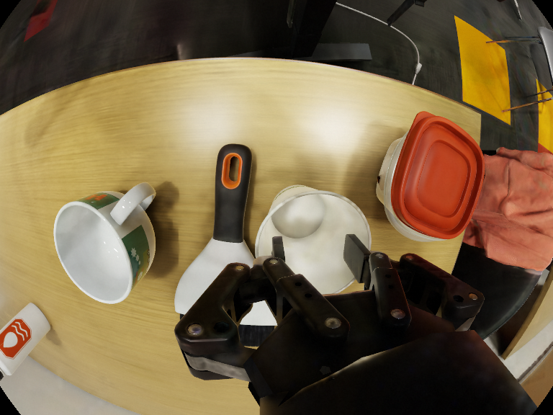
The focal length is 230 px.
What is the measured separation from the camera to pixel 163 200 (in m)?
0.252

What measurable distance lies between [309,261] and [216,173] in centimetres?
13.0

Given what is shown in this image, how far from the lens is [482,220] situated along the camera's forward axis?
1.170 ft

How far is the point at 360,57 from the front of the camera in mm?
759

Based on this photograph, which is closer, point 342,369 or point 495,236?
point 342,369

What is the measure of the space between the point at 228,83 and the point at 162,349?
437 millimetres

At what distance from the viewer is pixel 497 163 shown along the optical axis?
0.330 meters

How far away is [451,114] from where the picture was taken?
23.5 cm

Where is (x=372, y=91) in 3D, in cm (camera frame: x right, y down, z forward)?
(11.4, -13.7, 22.7)

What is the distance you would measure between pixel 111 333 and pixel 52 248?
19.8 centimetres

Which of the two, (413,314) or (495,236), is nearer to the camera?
(413,314)

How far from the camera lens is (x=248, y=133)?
0.237m

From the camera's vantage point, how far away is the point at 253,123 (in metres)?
0.234

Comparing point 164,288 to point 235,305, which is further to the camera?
point 164,288

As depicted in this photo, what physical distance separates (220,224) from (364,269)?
0.154m

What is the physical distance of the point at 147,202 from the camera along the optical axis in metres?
0.235

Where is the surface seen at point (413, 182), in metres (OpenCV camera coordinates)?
(0.121, -0.022, 0.174)
